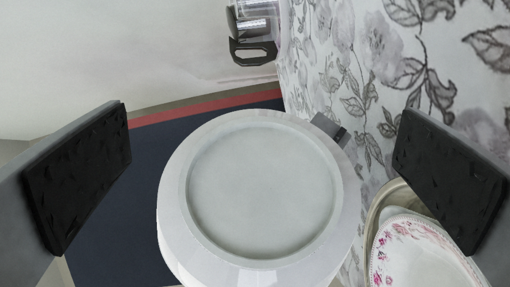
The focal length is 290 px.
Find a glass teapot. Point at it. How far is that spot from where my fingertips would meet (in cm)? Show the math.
Where the fingertips would meet: at (265, 133), depth ≈ 9.5 cm
Glass teapot: at (256, 28), depth ≈ 57.4 cm
Ahead = object depth − fingertip depth = 57.4 − 9.5 = 47.9 cm
Right of the fingertips ≈ 0.4 cm
Down from the fingertips ≈ -26.0 cm
Distance = √(ahead² + right² + down²) = √(47.9² + 0.4² + (-26.0)²) = 54.5 cm
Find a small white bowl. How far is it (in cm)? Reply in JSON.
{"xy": [241, 178], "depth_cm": 12.0}
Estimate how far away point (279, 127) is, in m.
0.132
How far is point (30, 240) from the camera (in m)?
0.045
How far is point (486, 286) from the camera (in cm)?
9.4
